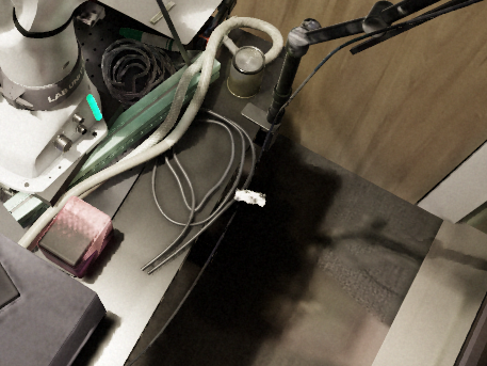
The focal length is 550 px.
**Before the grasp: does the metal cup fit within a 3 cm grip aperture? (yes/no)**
no

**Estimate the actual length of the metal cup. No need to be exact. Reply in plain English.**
In real life, the metal cup is about 9 cm long.

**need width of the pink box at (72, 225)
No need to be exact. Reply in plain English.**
Side to side, the width of the pink box at (72, 225) is about 9 cm.

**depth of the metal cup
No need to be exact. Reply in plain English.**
The distance from the camera to the metal cup is 91 cm.

